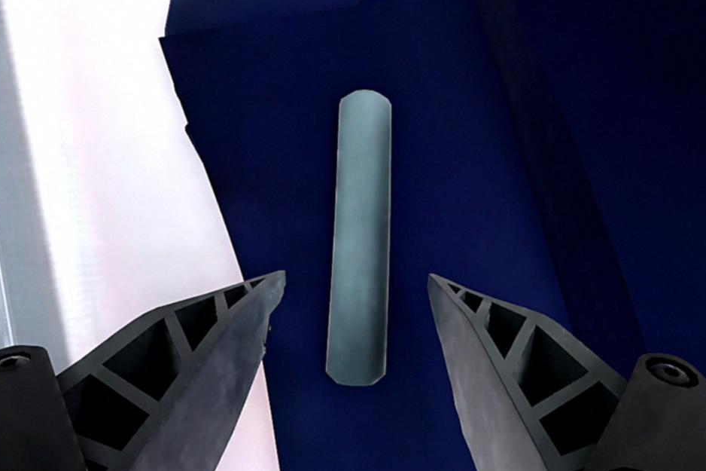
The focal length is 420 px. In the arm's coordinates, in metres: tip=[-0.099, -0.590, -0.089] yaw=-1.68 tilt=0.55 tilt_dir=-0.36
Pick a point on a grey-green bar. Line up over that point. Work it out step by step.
Grey-green bar: at (369, 175)
Going straight down, the gripper lands at: (354, 280)
Gap right in the image ≈ 0.004 m
Gap up in the image ≈ 0.032 m
Image right, in the arm's axes = (cos(yaw), sin(yaw)) = (cos(-1.68), sin(-1.68)) = (-0.109, -0.994)
Image up, in the arm's axes = (-sin(yaw), cos(yaw)) = (0.994, -0.109)
Move = gap right * image right + gap up * image up = 0.004 * (-0.109, -0.994) + 0.032 * (0.994, -0.109) = (0.031, -0.007) m
Goal = tip + move = (-0.099, -0.590) + (0.031, -0.007) = (-0.068, -0.597) m
Distance to move = sqrt(0.031^2 + (-0.007)^2) = 0.032 m
Lined up already (within 0.02 m)? 0.032 >= 0.02, so no
